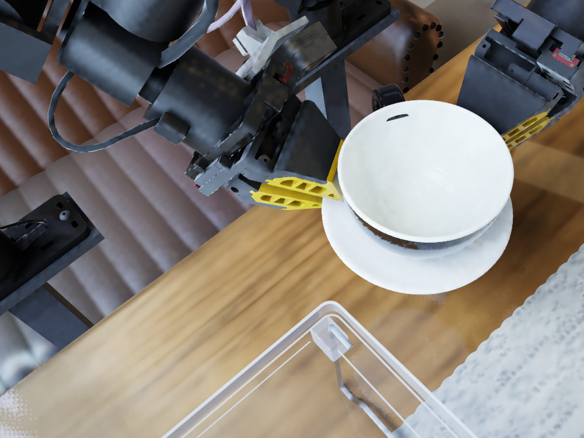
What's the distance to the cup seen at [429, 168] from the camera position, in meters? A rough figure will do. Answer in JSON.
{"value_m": 0.41}
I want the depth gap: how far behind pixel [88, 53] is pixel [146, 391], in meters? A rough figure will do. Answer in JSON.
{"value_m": 0.19}
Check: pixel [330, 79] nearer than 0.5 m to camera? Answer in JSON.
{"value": false}
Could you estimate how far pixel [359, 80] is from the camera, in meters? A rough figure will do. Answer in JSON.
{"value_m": 1.18}
